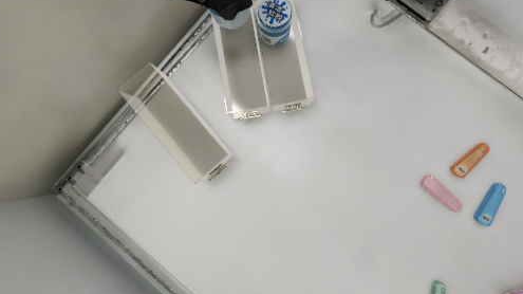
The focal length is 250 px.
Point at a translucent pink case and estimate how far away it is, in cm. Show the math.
Location: (428, 181)
Opposite edges: (423, 177), (457, 208)
Size in pixels = sqrt((457 - 423)^2 + (208 - 177)^2) = 46 px
Physical size ≈ 8.5 cm
Depth = focal length * physical size / size in pixels = 250 * 8.5 / 46 = 46.2 cm
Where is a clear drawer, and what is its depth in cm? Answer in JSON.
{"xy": [237, 46], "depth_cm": 52.7}
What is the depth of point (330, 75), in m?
0.52
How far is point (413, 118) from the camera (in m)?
0.51
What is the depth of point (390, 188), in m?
0.50
